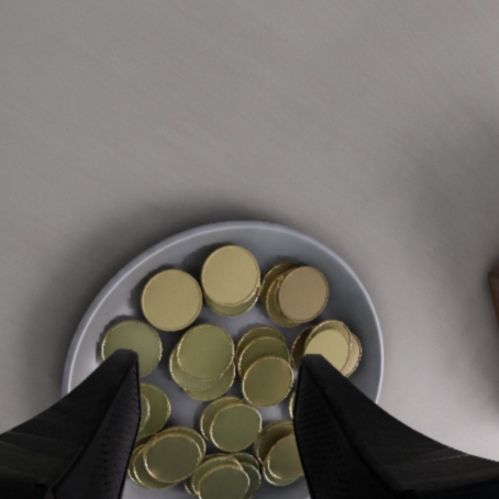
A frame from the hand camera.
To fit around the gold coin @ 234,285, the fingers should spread 3.3 centimeters.
